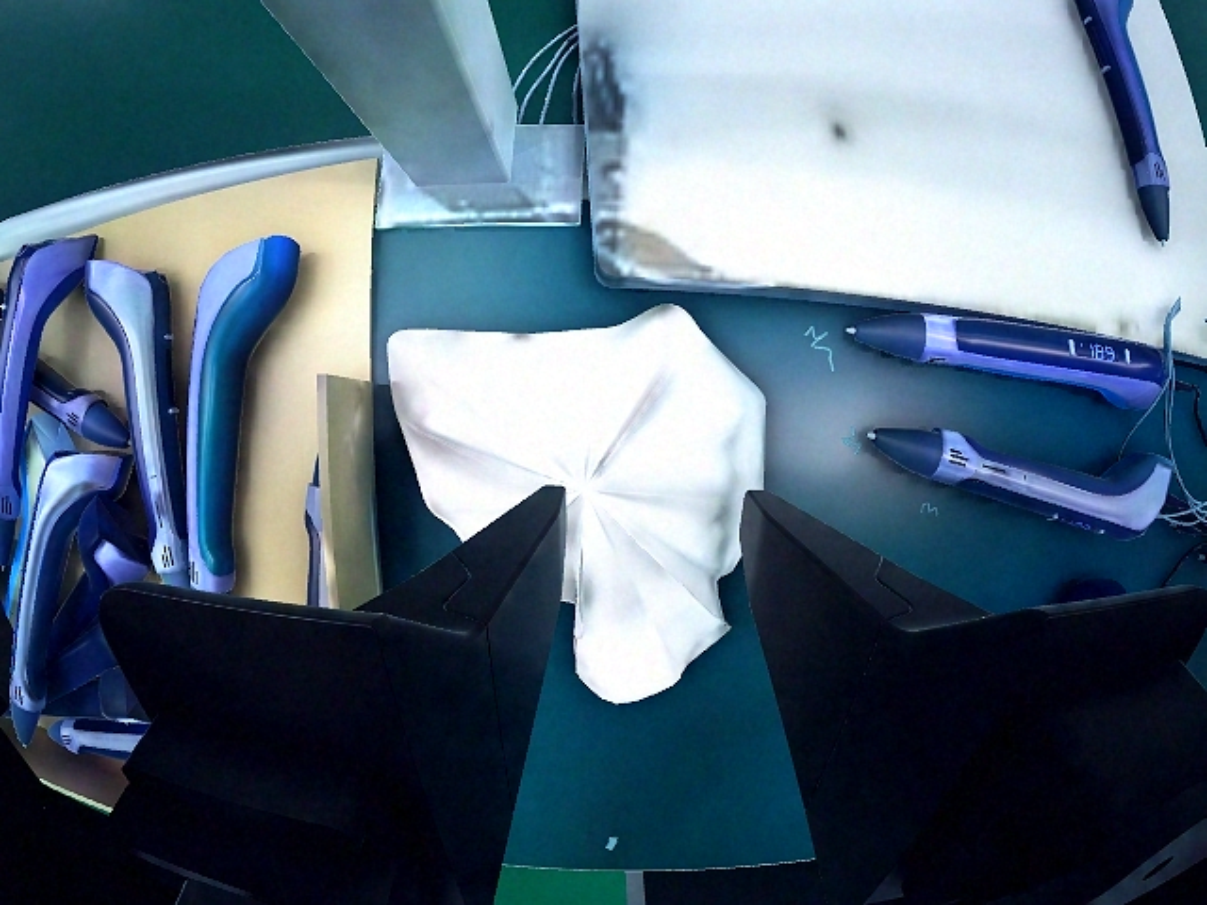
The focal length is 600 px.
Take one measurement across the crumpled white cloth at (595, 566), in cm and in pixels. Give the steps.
Real size ≈ 14.5 cm
Edges: (571, 330), (609, 701)
Apparent size = √((609 - 571)² + (701 - 330)²) = 373 px
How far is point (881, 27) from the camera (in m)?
0.212
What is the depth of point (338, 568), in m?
0.194
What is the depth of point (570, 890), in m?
1.058
